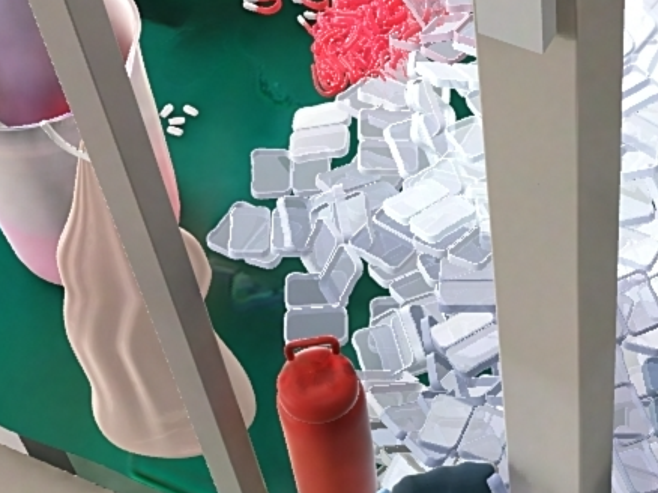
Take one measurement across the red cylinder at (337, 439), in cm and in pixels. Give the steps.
Actual size ≈ 6.8 cm
Opposite edges: (287, 447), (372, 434)
Size in pixels = √((372 - 287)² + (447 - 434)²) = 86 px
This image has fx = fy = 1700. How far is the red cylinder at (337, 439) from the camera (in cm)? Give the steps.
Depth = focal length · actual size / size in pixels = 1700 · 6.8 / 86 = 134.4 cm
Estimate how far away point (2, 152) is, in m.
1.40
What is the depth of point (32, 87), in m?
1.56
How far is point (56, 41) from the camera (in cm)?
96.3
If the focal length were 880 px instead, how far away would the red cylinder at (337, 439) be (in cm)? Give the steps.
Depth = focal length · actual size / size in pixels = 880 · 6.8 / 86 = 69.6 cm
